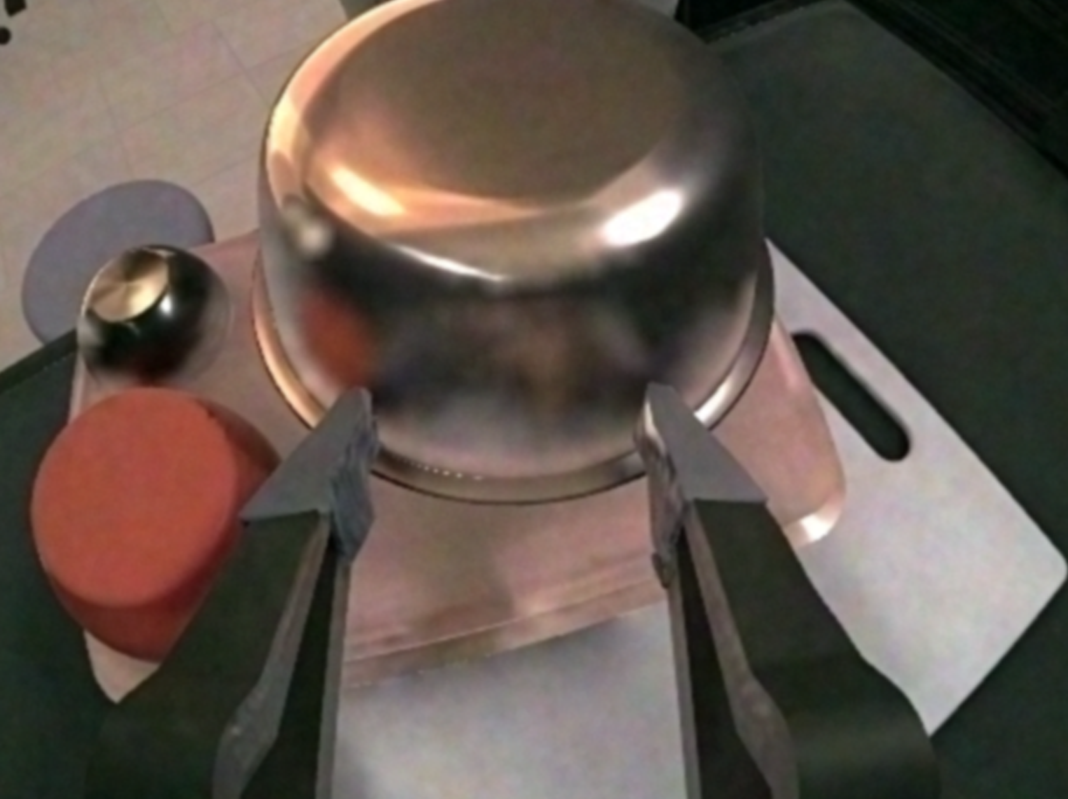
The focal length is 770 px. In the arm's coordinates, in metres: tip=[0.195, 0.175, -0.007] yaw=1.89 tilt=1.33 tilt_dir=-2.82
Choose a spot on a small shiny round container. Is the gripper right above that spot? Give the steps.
Small shiny round container: at (157, 316)
Spot straight below the gripper: (515, 519)
Error right in the image ~ -0.098 m
Error up in the image ~ 0.046 m
Image right, in the arm's axes = (cos(yaw), sin(yaw)) = (cos(1.89), sin(1.89)) = (-0.314, 0.949)
Image up, in the arm's axes = (-sin(yaw), cos(yaw)) = (-0.949, -0.314)
Move = error right * image right + error up * image up = -0.098 * (-0.314, 0.949) + 0.046 * (-0.949, -0.314) = (-0.013, -0.107) m
Target = tip + move = (0.195, 0.175) + (-0.013, -0.107) = (0.182, 0.068) m
Distance to move = sqrt((-0.013)**2 + (-0.107)**2) = 0.108 m
Lined up (within 0.02 m)? 0.108 >= 0.02, so no
